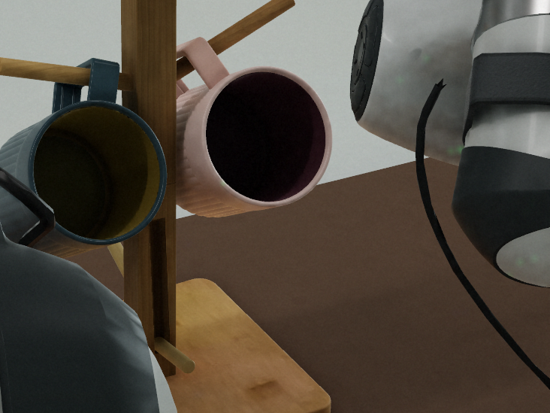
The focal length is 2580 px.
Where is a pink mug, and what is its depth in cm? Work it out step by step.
Location: (255, 161)
Opposite edges: (254, 66), (254, 210)
Apparent size = 210 − 66 = 144 px
Physical size ≈ 8.2 cm
Distance = focal length × physical size / apparent size = 2580 × 8.2 / 144 = 146.9 cm
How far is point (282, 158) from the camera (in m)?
1.544
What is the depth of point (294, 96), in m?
1.503
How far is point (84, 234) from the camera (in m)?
1.514
